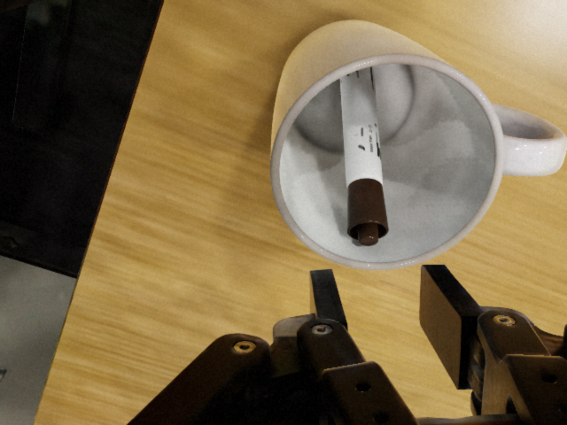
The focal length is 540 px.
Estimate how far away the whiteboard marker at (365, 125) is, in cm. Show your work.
Physical size ≈ 1.7 cm
Opposite edges: (342, 127), (378, 125)
Size in the image = √((378 - 342)² + (127 - 125)²) = 36 px
Distance from the camera = focal length · physical size / size in the image = 540 · 1.7 / 36 = 25.5 cm
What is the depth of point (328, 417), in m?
0.101
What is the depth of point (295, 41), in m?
0.303
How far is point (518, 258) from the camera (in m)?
0.375
